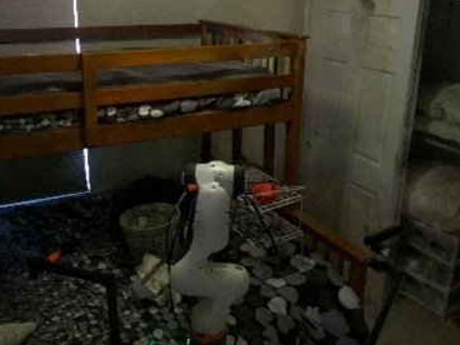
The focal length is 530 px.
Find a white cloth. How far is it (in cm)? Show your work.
Location: (150, 286)
Opposite edges: (150, 298), (158, 258)
Size in the image = sqrt((158 - 150)^2 + (298 - 258)^2) = 41 px
Real size ≈ 16.6 cm
Distance from the camera = focal length * real size / size in the image = 530 * 16.6 / 41 = 214.6 cm
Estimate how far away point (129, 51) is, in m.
2.12
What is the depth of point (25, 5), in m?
2.84
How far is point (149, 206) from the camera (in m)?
2.57
